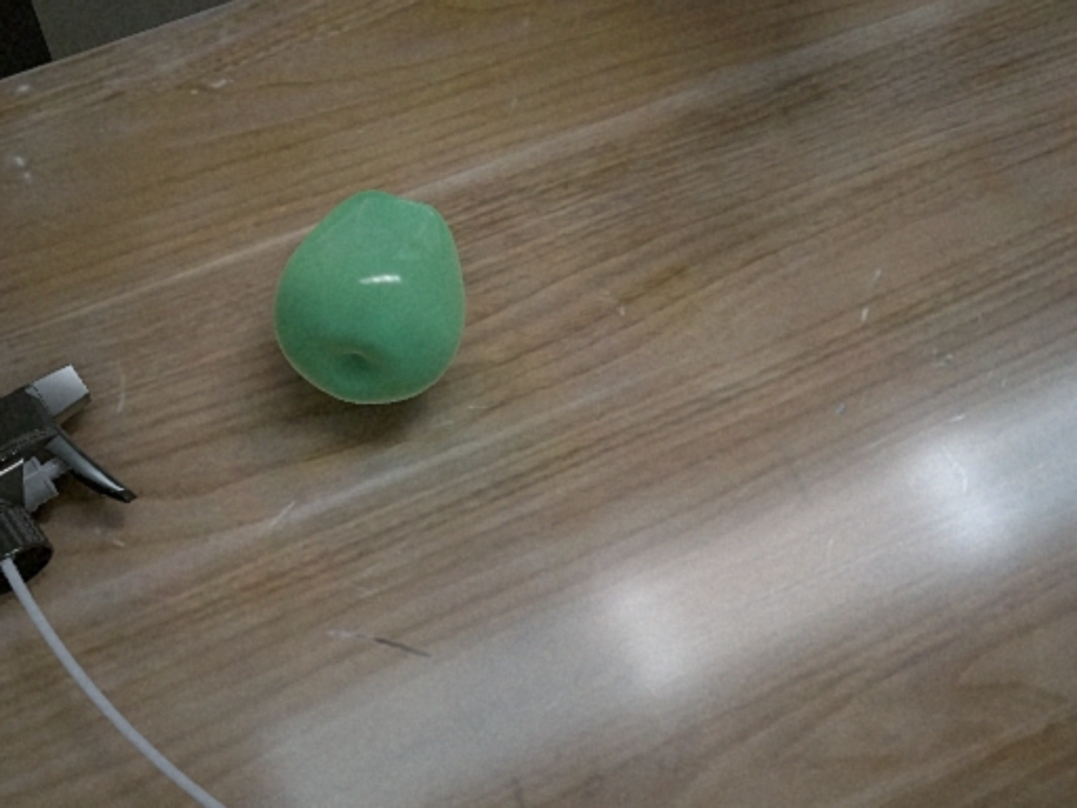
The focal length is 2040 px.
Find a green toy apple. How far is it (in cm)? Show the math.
Position in the image: (388, 283)
Opposite edges: (369, 189), (369, 403)
Span in pixels = 403 - 189 = 214 px
True span ≈ 7.8 cm
Depth = focal length × true span / span in pixels = 2040 × 7.8 / 214 = 74.4 cm
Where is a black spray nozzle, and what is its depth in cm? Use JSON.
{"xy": [36, 455], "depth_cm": 73.0}
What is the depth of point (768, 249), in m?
0.795
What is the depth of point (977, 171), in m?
0.811
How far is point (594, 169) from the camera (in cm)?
80.6
